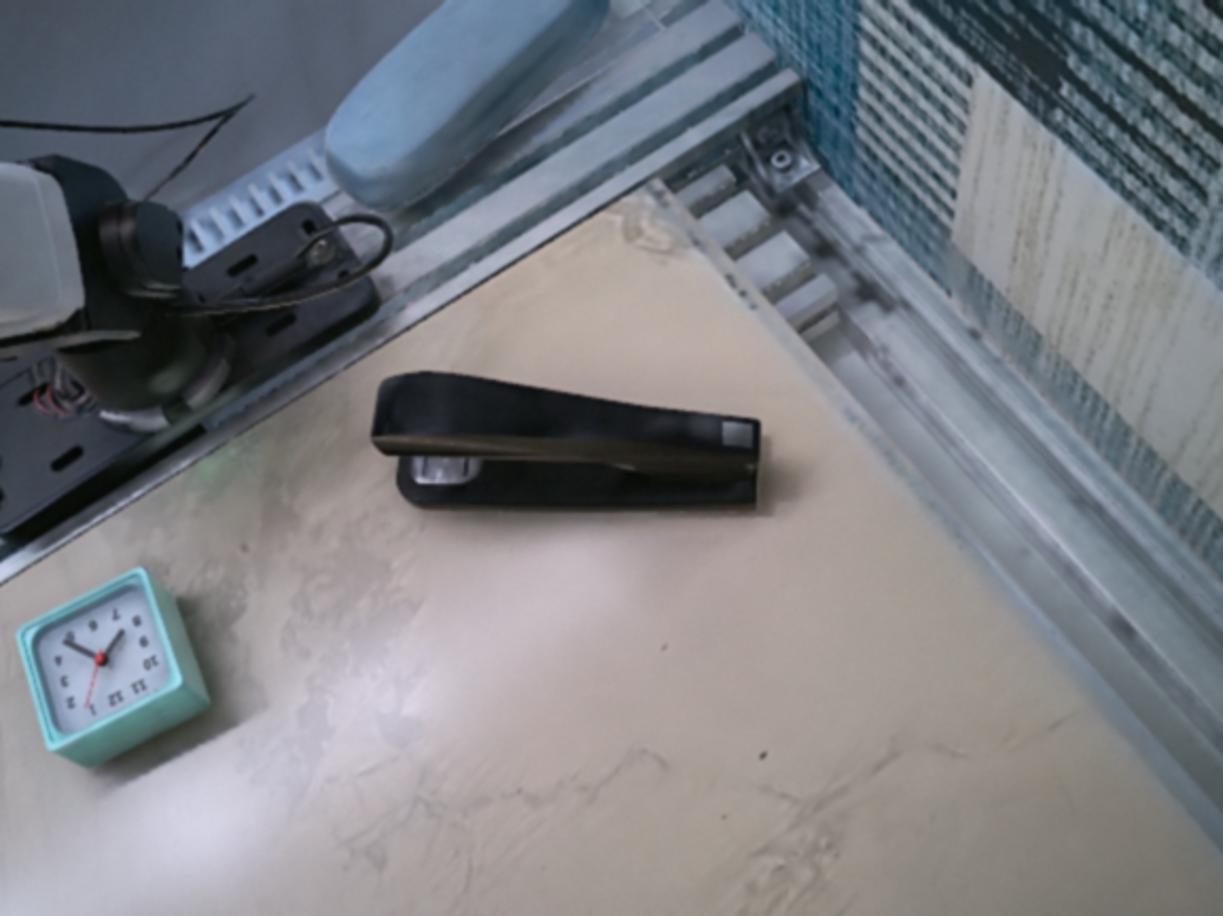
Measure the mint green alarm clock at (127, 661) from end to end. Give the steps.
Actual size ≈ 6.4 cm
Edge pixels: (36, 706), (186, 632)
Size in the image = √((186 - 36)² + (706 - 632)²) = 167 px
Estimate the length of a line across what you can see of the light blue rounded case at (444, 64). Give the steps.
Actual size ≈ 6.4 cm
Edge pixels: (413, 30), (504, 127)
Size in the image = √((504 - 413)² + (127 - 30)²) = 133 px
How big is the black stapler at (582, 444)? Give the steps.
Actual size ≈ 15.1 cm
Edge pixels: (371, 439), (760, 450)
Size in the image = √((760 - 371)² + (450 - 439)²) = 389 px
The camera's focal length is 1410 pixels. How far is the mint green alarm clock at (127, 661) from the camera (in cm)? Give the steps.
Depth = focal length × actual size / size in the image = 1410 × 6.4 / 167 = 54.0 cm
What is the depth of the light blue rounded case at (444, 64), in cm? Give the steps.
Depth = focal length × actual size / size in the image = 1410 × 6.4 / 133 = 67.8 cm
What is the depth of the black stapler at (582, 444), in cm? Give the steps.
Depth = focal length × actual size / size in the image = 1410 × 15.1 / 389 = 54.7 cm
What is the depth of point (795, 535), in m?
0.558
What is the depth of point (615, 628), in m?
0.556
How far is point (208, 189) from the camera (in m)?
0.696
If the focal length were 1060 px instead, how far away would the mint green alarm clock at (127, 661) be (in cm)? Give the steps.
Depth = focal length × actual size / size in the image = 1060 × 6.4 / 167 = 40.6 cm
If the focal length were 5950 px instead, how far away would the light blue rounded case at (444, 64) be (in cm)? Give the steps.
Depth = focal length × actual size / size in the image = 5950 × 6.4 / 133 = 286.3 cm
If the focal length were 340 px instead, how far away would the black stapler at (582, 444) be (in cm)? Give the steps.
Depth = focal length × actual size / size in the image = 340 × 15.1 / 389 = 13.2 cm
